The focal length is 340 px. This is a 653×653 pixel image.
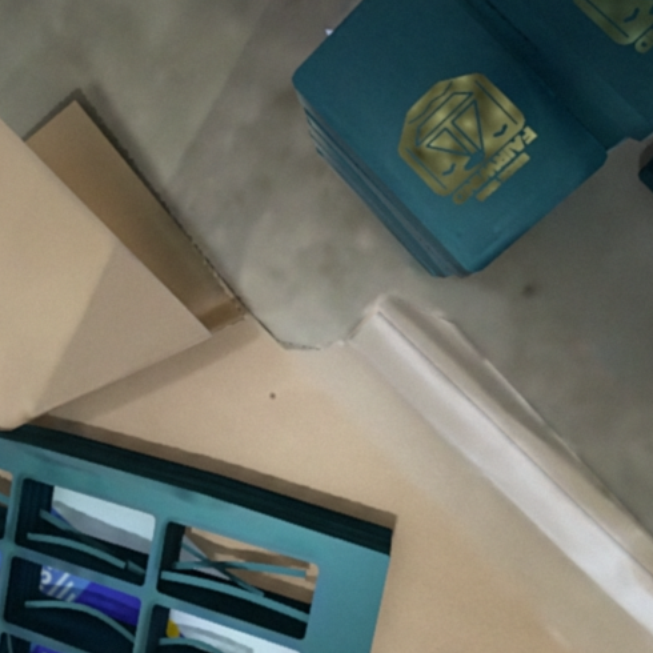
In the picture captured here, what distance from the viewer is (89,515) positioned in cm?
21.2

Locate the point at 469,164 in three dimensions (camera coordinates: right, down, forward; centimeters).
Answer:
(4.4, -5.0, 10.1)

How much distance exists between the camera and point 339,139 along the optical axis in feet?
0.366

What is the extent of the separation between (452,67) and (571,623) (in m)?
0.255

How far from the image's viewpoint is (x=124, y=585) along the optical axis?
0.185 meters

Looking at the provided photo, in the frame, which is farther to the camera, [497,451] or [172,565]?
[172,565]

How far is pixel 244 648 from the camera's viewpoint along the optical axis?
196 mm

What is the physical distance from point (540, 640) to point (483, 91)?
252mm

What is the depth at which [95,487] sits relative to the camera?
18.6 centimetres

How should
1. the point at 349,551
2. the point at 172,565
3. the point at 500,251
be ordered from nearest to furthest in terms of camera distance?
the point at 500,251
the point at 349,551
the point at 172,565

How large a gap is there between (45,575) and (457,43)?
13.64 inches

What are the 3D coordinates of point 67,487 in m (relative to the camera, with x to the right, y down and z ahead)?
(-0.142, 0.088, 0.189)

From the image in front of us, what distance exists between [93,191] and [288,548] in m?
0.232

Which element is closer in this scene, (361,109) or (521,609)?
(361,109)

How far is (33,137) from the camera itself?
0.704 feet

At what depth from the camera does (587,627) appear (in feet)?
0.547

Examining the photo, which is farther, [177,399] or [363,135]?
[177,399]

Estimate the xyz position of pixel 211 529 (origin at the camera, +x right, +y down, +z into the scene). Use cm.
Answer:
(-5.8, 10.4, 17.5)

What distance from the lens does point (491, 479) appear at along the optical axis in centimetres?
17.1

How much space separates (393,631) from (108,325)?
227 millimetres

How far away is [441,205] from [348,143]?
36 millimetres

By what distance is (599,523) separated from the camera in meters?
0.165

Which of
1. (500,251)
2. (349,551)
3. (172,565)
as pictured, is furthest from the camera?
(172,565)
